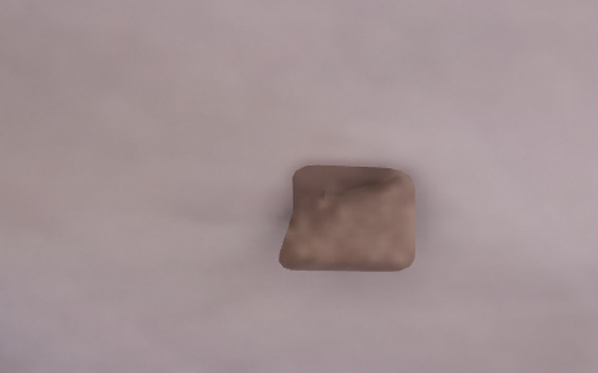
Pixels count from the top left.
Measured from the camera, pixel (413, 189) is 14.0cm away.
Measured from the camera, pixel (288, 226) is 14.6cm away.
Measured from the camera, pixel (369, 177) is 13.9cm away.
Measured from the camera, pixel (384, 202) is 14.0cm away.
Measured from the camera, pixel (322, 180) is 14.0cm away.
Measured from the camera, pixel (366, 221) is 14.0cm away.
